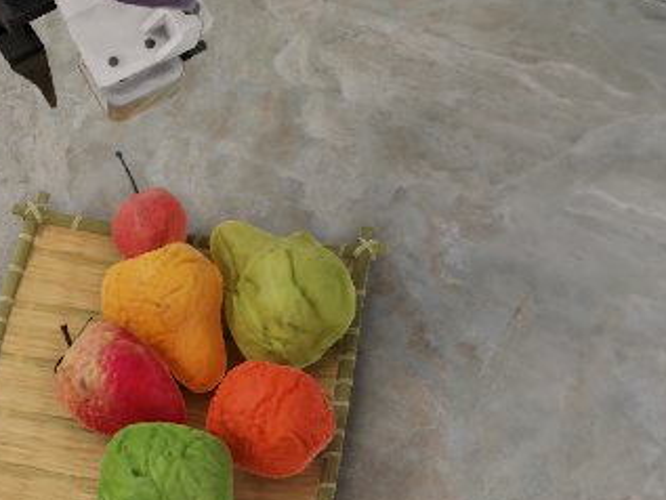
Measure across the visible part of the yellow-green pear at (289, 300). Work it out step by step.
Physical size ~ 7.2 cm
Endpoints: (275, 237), (305, 365)
Size in the image = sqrt((305 - 275)**2 + (365 - 237)**2) = 131 px
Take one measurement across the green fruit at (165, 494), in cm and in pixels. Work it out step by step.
Physical size ~ 6.8 cm
Endpoints: (97, 494), (232, 494)
Size in the image = 232 - 97 = 135 px
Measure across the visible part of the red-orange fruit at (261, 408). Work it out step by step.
Physical size ~ 6.3 cm
Endpoints: (227, 374), (313, 460)
Size in the image = sqrt((313 - 227)**2 + (460 - 374)**2) = 122 px
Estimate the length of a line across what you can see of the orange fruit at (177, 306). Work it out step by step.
Physical size ~ 7.3 cm
Endpoints: (123, 260), (224, 346)
Size in the image = sqrt((224 - 123)**2 + (346 - 260)**2) = 133 px
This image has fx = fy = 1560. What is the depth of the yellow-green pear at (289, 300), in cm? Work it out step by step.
Distance = focal length * physical size / size in the image = 1560 * 7.2 / 131 = 85.7 cm
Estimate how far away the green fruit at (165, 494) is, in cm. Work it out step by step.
Distance = focal length * physical size / size in the image = 1560 * 6.8 / 135 = 78.6 cm
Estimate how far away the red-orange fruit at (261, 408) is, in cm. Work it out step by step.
Distance = focal length * physical size / size in the image = 1560 * 6.3 / 122 = 80.6 cm
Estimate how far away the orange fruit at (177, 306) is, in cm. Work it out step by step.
Distance = focal length * physical size / size in the image = 1560 * 7.3 / 133 = 85.6 cm
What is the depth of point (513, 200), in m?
0.935
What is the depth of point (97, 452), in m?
0.859
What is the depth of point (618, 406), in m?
0.857
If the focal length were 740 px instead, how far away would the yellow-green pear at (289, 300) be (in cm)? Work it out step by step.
Distance = focal length * physical size / size in the image = 740 * 7.2 / 131 = 40.7 cm
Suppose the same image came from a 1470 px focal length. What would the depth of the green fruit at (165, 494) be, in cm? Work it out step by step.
Distance = focal length * physical size / size in the image = 1470 * 6.8 / 135 = 74.0 cm
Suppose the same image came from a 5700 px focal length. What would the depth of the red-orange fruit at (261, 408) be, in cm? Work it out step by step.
Distance = focal length * physical size / size in the image = 5700 * 6.3 / 122 = 294.3 cm
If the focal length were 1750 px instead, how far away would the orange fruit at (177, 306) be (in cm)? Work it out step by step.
Distance = focal length * physical size / size in the image = 1750 * 7.3 / 133 = 96.1 cm
